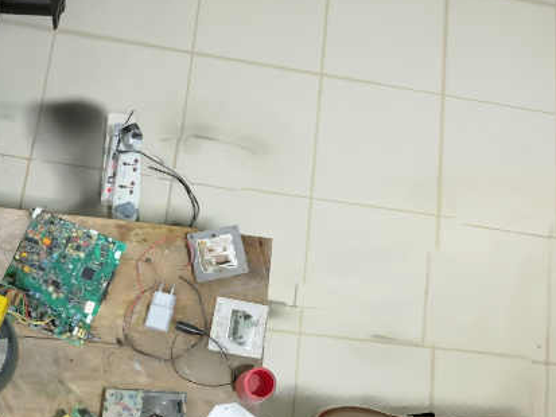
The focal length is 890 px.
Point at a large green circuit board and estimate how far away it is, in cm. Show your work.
Pixel: (57, 271)
Edges: (38, 330), (82, 226)
Size in pixels = √((82 − 38)² + (330 − 226)²) = 113 px
Real size ≈ 18.1 cm
Distance = focal length × real size / size in pixels = 890 × 18.1 / 113 = 142.6 cm
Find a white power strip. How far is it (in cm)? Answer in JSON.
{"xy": [125, 211], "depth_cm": 193.9}
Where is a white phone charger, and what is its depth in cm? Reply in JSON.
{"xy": [160, 304], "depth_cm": 145.4}
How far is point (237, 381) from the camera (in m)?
1.453
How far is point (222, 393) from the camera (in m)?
1.456
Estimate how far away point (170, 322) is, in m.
1.468
